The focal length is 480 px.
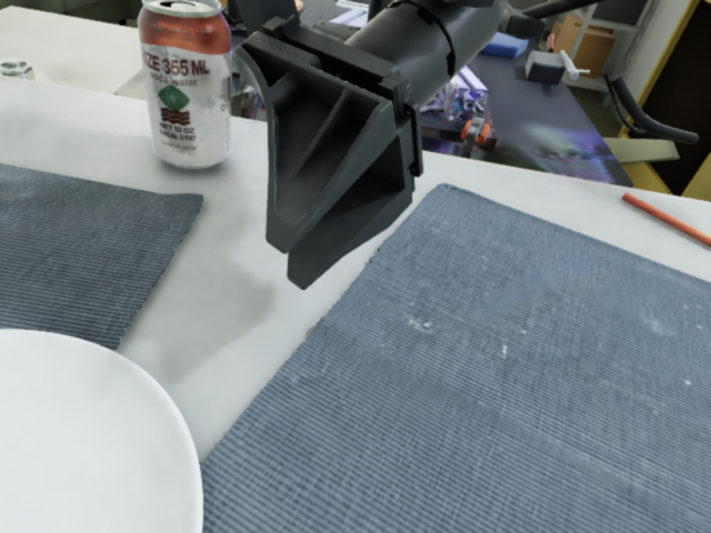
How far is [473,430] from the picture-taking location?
25.0 centimetres

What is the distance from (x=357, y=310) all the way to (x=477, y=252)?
0.394 feet

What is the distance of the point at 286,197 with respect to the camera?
21.5cm

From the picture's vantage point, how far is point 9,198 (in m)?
0.34

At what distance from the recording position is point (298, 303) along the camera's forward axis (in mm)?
304

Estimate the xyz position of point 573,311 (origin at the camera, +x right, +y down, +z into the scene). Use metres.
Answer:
(0.153, 0.031, 0.333)

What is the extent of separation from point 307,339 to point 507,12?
3.352 ft

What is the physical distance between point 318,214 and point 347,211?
0.05m

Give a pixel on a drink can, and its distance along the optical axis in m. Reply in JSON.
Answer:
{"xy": [171, 28], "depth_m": 0.327}

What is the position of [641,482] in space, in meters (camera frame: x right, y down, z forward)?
(0.145, 0.109, 0.241)

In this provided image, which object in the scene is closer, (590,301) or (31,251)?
(31,251)

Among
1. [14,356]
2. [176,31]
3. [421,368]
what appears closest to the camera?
[14,356]

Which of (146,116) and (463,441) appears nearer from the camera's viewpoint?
(463,441)

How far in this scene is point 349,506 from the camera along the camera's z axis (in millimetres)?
212

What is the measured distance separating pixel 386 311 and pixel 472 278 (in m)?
0.08

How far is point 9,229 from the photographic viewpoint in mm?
313

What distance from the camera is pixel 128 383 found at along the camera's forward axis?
0.22 meters

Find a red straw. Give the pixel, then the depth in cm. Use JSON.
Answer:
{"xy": [700, 238], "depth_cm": 43.0}

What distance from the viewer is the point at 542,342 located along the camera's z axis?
1.003 ft
